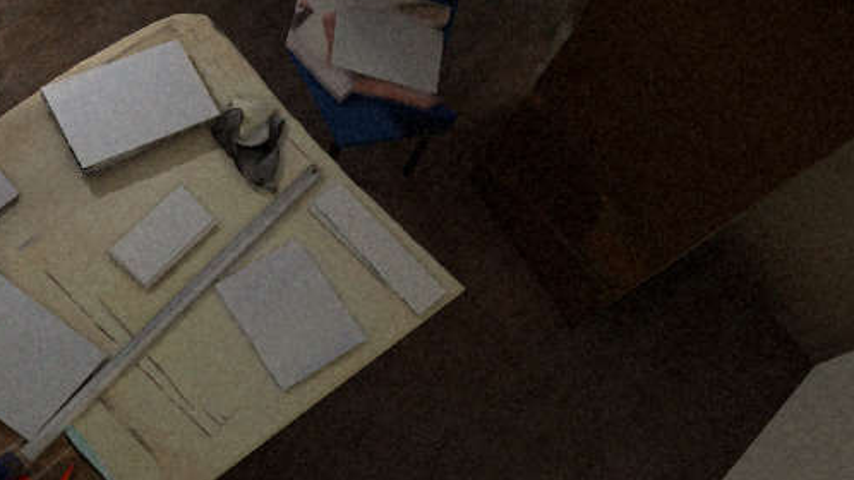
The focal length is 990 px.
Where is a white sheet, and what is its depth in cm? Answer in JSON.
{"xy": [288, 292], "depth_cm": 201.2}
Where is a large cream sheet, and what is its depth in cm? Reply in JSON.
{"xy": [220, 374], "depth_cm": 192.3}
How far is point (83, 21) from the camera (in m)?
2.928
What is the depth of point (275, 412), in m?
1.921
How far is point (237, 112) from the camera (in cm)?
210.5
